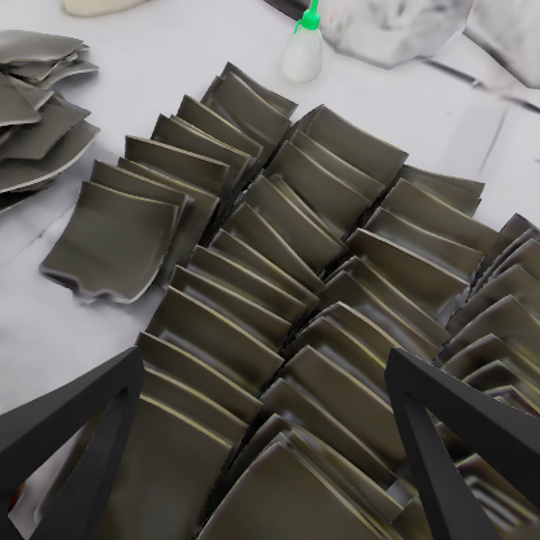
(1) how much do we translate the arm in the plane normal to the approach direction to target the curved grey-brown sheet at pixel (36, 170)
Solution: Left by 26.5 cm, up by 2.1 cm.
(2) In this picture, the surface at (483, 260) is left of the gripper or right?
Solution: Right.
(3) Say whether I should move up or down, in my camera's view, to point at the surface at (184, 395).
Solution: Down.
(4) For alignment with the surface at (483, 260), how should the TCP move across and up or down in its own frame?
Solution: Right by 28.7 cm, down by 8.4 cm.
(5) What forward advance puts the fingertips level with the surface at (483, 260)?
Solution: About 29.3 cm.
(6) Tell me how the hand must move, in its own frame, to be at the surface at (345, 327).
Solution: Right by 8.6 cm, down by 10.3 cm, forward by 16.2 cm.
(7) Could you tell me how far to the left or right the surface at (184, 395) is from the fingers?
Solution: Left by 6.4 cm.
